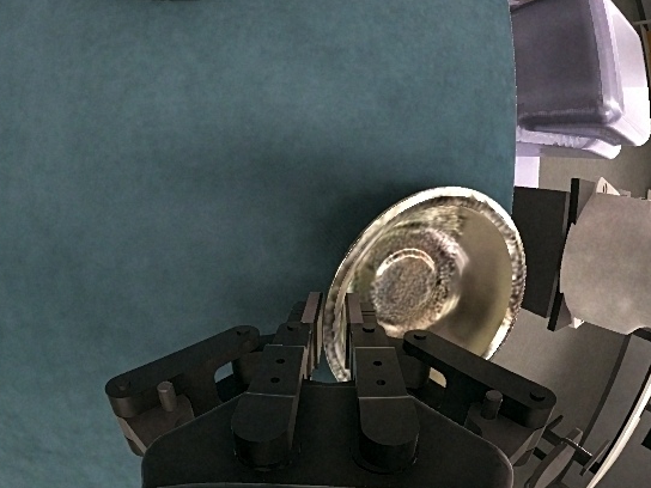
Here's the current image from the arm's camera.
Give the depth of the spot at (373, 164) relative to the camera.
approx. 0.180m
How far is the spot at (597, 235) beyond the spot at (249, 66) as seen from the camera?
approx. 0.090m
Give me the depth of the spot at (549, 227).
approx. 0.280m
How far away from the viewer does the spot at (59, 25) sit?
approx. 0.102m
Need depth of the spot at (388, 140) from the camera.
approx. 0.180m
